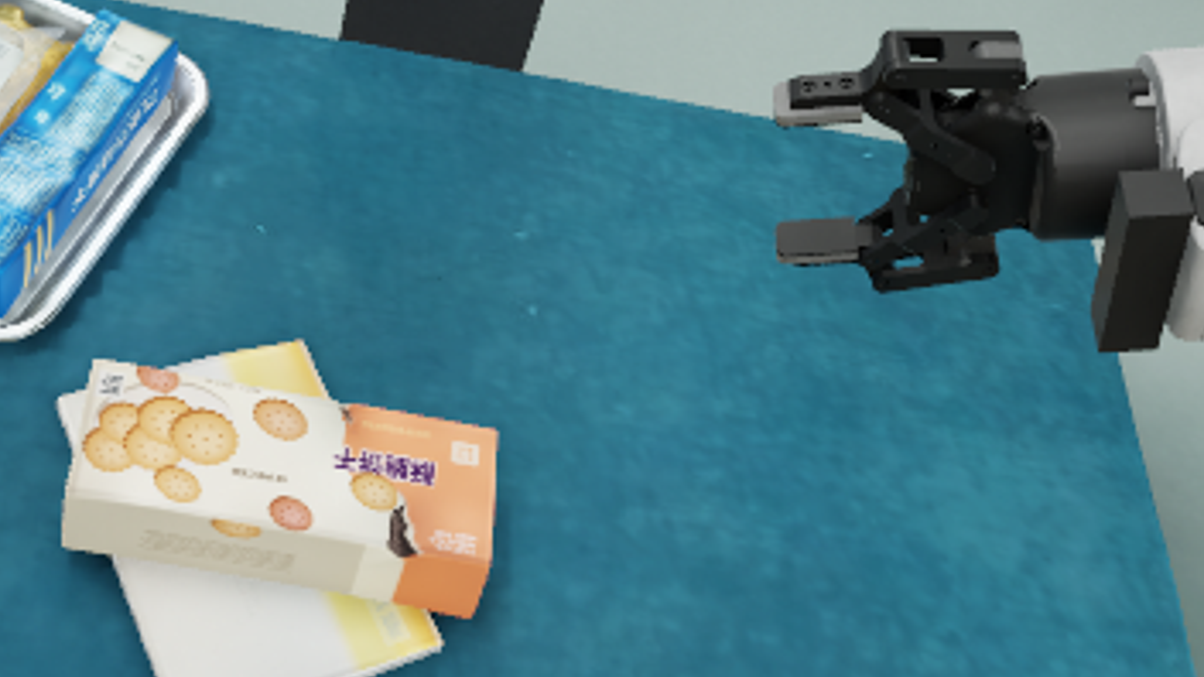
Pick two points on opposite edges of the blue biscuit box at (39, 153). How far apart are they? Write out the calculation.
Actual size ≈ 6.4 cm
Edge pixels: (6, 129), (95, 194)
Size in pixels = √((95 - 6)² + (194 - 129)²) = 110 px
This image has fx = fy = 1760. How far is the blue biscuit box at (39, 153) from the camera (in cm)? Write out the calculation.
Distance = focal length · actual size / size in pixels = 1760 · 6.4 / 110 = 102.4 cm
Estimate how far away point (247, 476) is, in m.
0.900
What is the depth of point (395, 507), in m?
0.909
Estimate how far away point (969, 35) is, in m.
0.751
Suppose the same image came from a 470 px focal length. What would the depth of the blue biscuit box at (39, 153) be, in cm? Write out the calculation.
Distance = focal length · actual size / size in pixels = 470 · 6.4 / 110 = 27.3 cm
